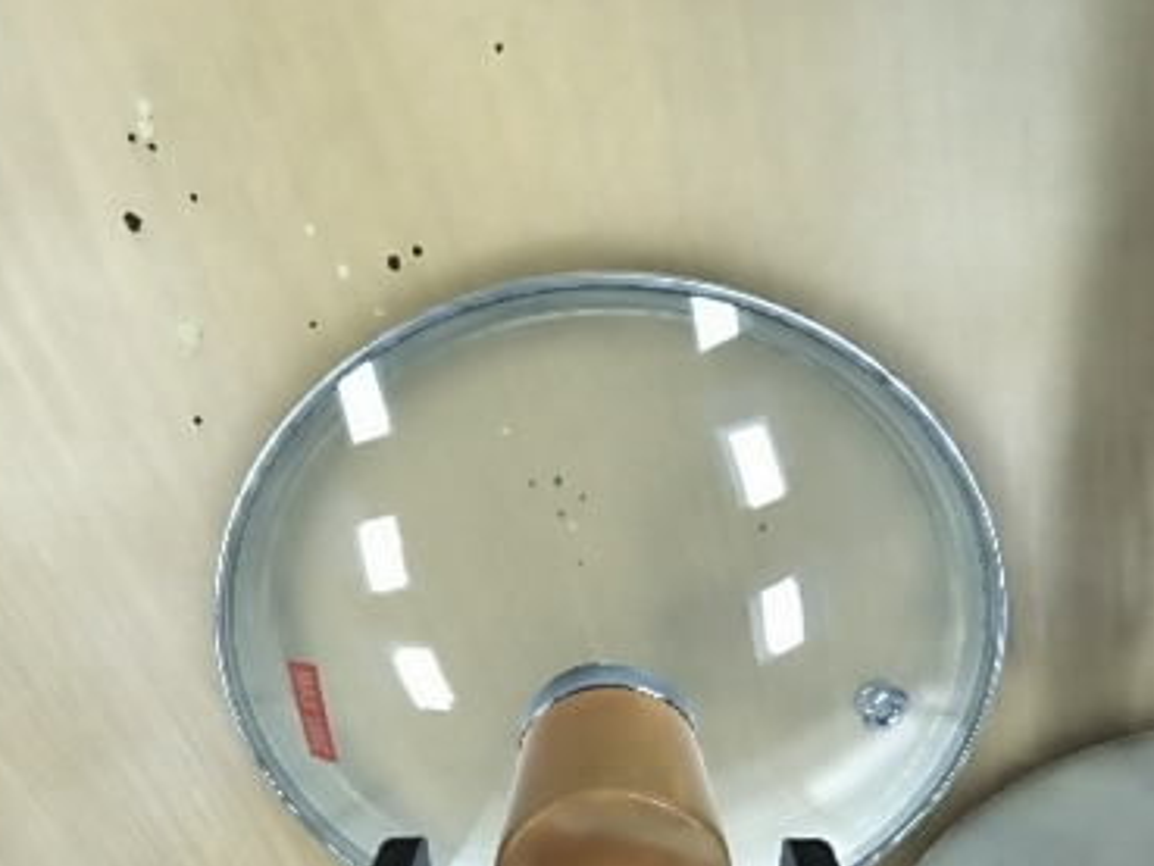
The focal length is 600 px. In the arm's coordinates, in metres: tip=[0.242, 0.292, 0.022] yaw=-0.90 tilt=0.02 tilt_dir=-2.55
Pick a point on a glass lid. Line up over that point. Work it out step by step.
Glass lid: pixel (708, 670)
Spot straight below the gripper: (605, 775)
Gap right in the image ≈ 0.019 m
Gap up in the image ≈ 0.024 m
Image right, in the arm's axes = (cos(yaw), sin(yaw)) = (cos(-0.90), sin(-0.90)) = (0.622, -0.783)
Image up, in the arm's axes = (-sin(yaw), cos(yaw)) = (0.783, 0.622)
Move = gap right · image right + gap up · image up = 0.019 · (0.622, -0.783) + 0.024 · (0.783, 0.622) = (0.031, 0.000) m
Goal = tip + move = (0.242, 0.292) + (0.031, 0.000) = (0.273, 0.292) m
Distance to move = √(0.031² + 0.000²) = 0.031 m
Lined up already (within 0.02 m)? 0.031 ≥ 0.02, so no
